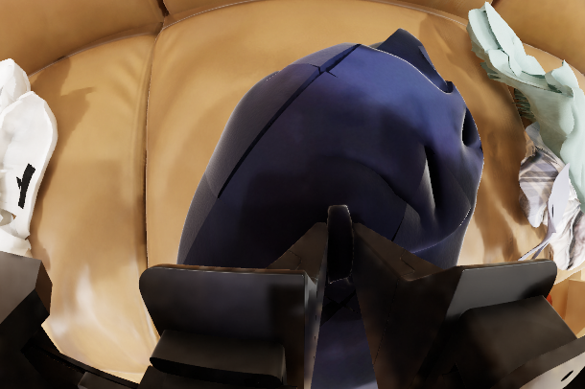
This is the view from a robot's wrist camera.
horizontal and vertical end effector correction for the teal cloth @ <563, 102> - Right by 244 mm, up by 95 mm.
the plaid garment @ <553, 197> left-right relation to gripper - Right.
axial distance tip to the teal cloth - 96 mm.
forward gripper travel left to the plaid garment @ <553, 197> - 97 mm.
